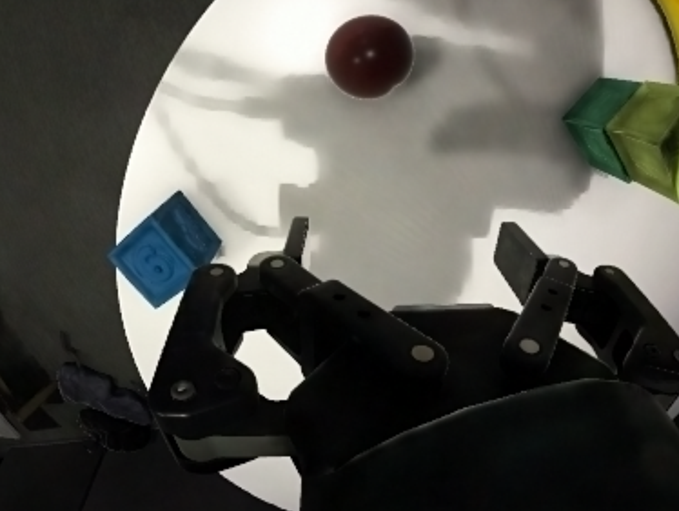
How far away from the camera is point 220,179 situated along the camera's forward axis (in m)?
0.263

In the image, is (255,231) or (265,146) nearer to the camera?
(265,146)

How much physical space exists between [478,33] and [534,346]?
0.753 feet

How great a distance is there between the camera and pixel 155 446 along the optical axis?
57.04 inches

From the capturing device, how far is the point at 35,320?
1.285 m

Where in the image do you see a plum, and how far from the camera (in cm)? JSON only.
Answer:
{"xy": [380, 66], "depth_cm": 18.4}

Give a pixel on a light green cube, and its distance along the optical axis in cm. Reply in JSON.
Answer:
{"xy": [672, 164], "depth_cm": 15.5}

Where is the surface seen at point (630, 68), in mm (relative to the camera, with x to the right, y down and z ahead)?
(249, -152, 221)

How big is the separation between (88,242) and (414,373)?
1363mm

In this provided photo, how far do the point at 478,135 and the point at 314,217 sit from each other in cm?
13.7

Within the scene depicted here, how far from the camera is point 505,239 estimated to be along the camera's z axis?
15.3cm

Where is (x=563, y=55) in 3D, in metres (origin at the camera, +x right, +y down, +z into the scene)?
(0.172, -0.148, 0.220)

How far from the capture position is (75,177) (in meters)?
0.990

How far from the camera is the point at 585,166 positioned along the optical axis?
26.3 centimetres

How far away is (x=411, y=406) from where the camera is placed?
7.2 cm

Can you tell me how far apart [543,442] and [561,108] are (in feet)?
0.943

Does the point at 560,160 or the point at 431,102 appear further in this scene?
the point at 560,160

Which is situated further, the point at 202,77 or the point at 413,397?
the point at 202,77

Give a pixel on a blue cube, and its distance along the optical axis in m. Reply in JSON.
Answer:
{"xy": [173, 251], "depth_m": 0.234}

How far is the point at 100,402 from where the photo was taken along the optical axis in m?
1.375
